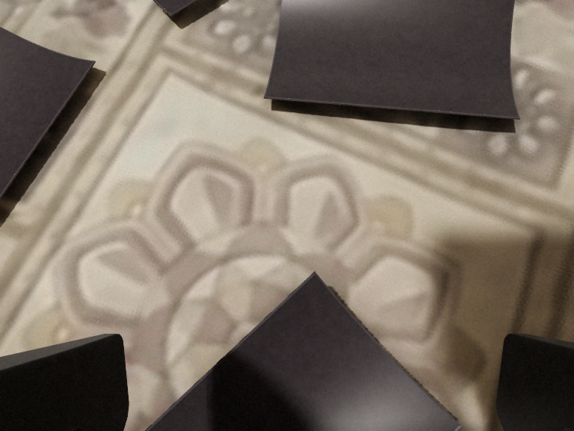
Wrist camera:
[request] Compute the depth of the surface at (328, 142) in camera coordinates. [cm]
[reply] 14.9cm
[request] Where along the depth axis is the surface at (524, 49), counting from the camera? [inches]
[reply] 6.1in
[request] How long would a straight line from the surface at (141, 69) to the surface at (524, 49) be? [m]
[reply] 0.135m
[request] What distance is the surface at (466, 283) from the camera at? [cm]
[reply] 13.0cm
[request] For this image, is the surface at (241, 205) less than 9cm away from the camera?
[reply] No
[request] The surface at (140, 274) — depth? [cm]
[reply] 13.3cm
